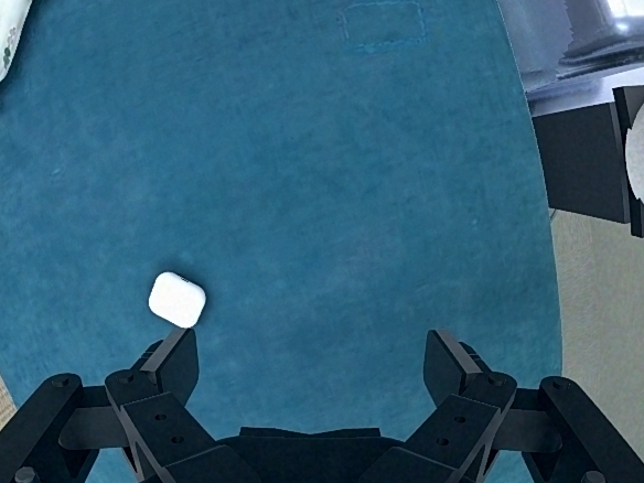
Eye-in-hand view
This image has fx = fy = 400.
The distance between the lens and the spot at pixel (332,294) is 39 cm.
Of the spot at pixel (585,410) and the spot at pixel (236,287), the one nearer the lens is the spot at pixel (585,410).
The scene depth at the spot at pixel (535,354) is 40 cm.
From the camera, the spot at pixel (410,93) is more distant than the spot at pixel (160,401) by 27 cm.
From the viewpoint of this photo, the spot at pixel (210,98) is 35 cm away.
The spot at pixel (535,354) and the spot at pixel (160,401) are 43 cm apart.
